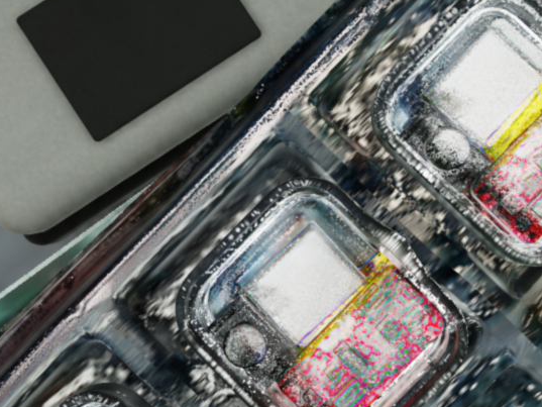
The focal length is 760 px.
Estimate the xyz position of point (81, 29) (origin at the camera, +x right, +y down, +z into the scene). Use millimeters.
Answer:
(-189, -174, 767)

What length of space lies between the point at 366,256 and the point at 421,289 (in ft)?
0.039

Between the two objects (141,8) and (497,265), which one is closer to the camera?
(497,265)

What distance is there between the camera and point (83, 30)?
2.517ft

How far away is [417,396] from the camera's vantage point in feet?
0.424

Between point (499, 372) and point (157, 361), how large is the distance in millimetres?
60

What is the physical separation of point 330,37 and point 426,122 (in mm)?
23

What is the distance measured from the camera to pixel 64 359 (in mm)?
139

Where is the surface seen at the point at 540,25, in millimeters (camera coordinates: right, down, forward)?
(48, -32, 132)

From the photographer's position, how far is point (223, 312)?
13.7 centimetres

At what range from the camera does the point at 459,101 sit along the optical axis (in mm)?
135

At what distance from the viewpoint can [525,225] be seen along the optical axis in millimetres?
132

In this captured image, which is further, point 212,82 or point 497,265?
point 212,82

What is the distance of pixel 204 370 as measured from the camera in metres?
0.143

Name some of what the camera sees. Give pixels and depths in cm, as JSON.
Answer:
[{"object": "black watch case", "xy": [517, 153], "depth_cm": 13.2}]

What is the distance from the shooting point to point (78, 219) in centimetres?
87.1

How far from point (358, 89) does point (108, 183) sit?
0.685m
